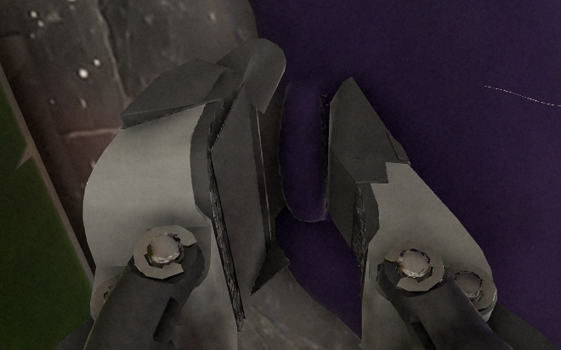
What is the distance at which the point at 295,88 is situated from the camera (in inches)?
5.09

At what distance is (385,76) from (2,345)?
10.1 cm

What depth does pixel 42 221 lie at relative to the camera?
152 millimetres

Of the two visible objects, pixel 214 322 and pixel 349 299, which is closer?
pixel 214 322

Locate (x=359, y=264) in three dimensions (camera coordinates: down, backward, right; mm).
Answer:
(18, -116, 16)

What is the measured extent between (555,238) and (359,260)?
0.047 metres

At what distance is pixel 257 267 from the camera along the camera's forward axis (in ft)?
0.429

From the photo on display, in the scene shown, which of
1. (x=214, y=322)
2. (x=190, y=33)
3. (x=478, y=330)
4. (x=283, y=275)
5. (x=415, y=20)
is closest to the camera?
(x=478, y=330)

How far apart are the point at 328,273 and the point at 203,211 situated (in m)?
0.069

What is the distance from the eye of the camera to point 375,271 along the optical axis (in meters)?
0.092

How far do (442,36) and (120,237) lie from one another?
0.247 feet

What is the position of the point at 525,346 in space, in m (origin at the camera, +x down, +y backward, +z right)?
(0.027, -0.090, 0.038)

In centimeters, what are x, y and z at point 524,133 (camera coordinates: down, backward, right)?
(-0.9, -12.1, 5.2)

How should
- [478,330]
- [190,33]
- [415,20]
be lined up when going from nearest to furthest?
[478,330] → [415,20] → [190,33]

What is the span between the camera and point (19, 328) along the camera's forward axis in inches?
5.19

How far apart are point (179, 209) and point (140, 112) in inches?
0.62

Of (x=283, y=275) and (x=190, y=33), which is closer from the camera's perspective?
(x=190, y=33)

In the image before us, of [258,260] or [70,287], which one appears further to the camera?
[70,287]

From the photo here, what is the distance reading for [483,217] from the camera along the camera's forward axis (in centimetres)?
13.2

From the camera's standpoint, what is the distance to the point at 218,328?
9.7 cm

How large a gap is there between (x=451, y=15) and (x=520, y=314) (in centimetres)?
7.4

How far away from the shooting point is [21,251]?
13.9 centimetres

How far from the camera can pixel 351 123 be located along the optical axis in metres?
0.117
